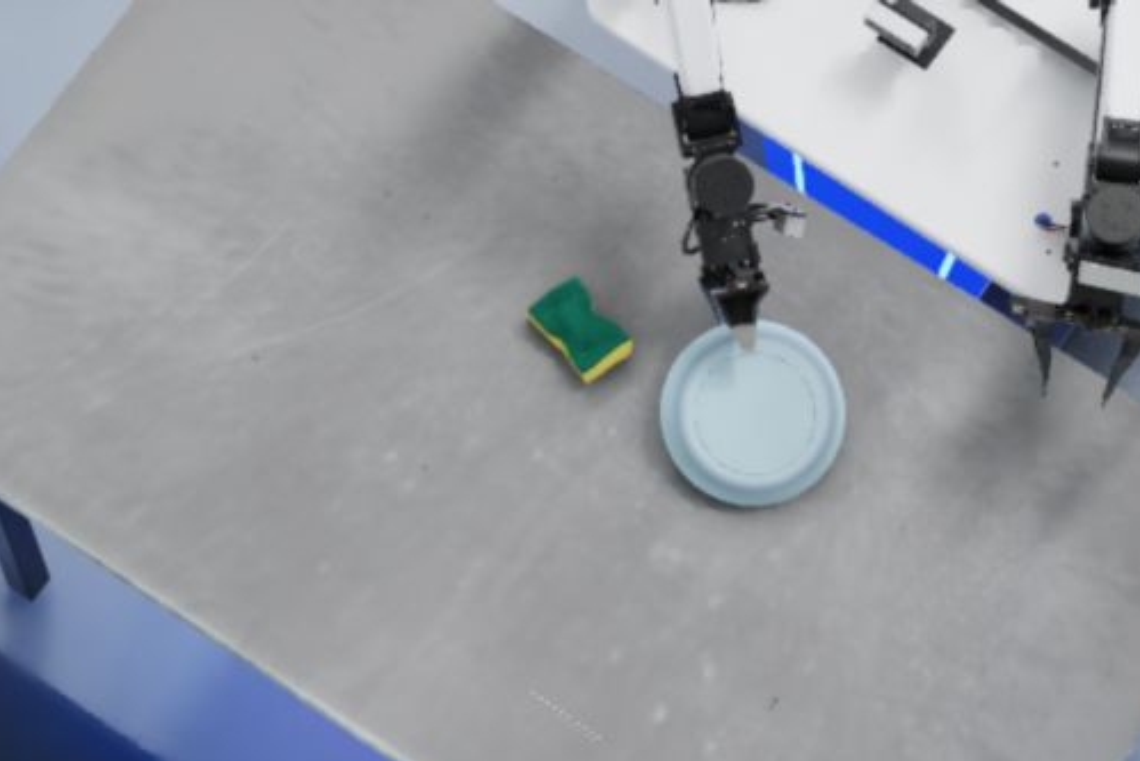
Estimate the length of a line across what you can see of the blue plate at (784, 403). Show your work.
True size ≈ 19.5 cm
Edges: (660, 412), (844, 412)
Apparent size = 844 - 660 = 184 px
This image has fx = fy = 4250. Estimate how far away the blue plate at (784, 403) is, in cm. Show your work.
Depth = focal length * true size / apparent size = 4250 * 19.5 / 184 = 450.4 cm
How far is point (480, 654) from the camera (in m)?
4.468
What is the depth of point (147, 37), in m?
4.732
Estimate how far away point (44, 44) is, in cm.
556.8
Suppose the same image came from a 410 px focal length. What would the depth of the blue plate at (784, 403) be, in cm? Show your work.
Depth = focal length * true size / apparent size = 410 * 19.5 / 184 = 43.5 cm
